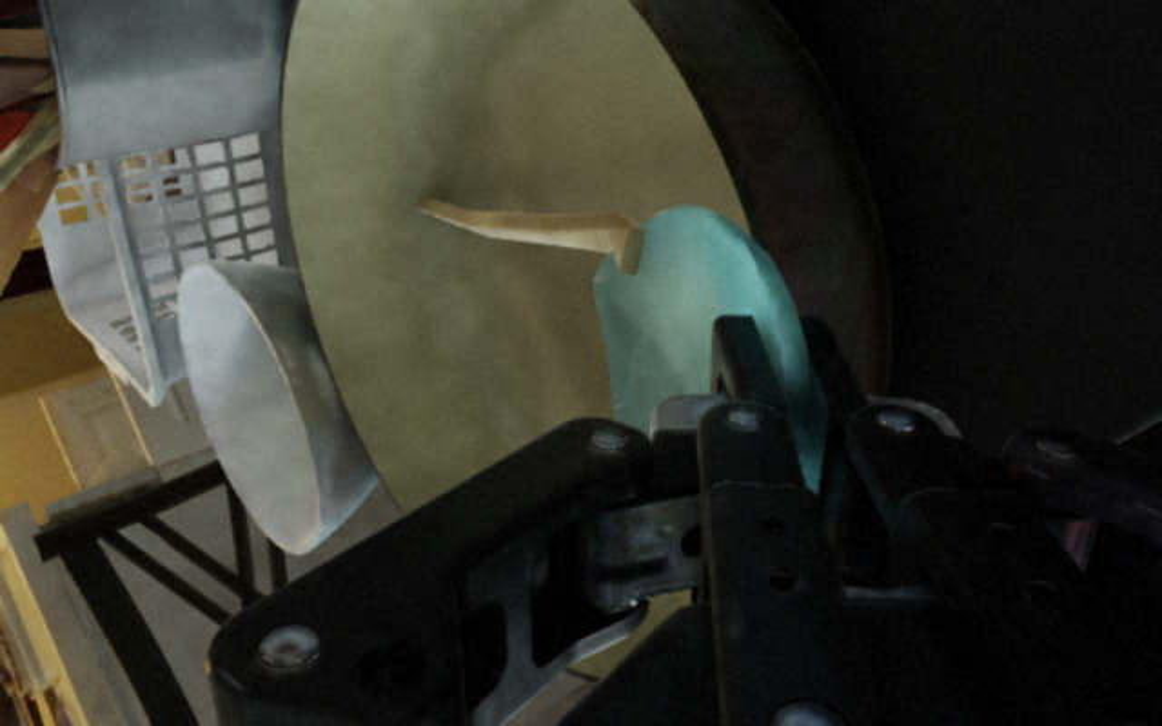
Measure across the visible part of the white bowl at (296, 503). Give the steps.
Physical size ≈ 14.2 cm
Edges: (215, 259), (325, 538)
Size in pixels = √((325 - 215)² + (538 - 259)²) = 300 px
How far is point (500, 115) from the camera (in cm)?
38.7
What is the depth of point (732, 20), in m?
0.24
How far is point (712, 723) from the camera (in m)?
0.08
